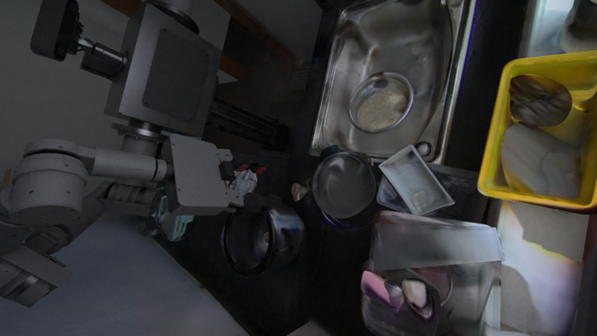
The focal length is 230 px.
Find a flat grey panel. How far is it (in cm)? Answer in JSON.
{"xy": [452, 248], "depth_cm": 37.0}
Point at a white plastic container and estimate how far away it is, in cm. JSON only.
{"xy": [399, 175], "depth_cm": 57.7}
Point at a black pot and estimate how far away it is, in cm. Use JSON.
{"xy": [262, 234], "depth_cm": 79.9}
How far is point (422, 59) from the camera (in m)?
0.80
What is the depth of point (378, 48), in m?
0.91
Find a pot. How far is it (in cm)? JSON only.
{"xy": [354, 179], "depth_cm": 69.4}
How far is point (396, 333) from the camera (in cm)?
39.4
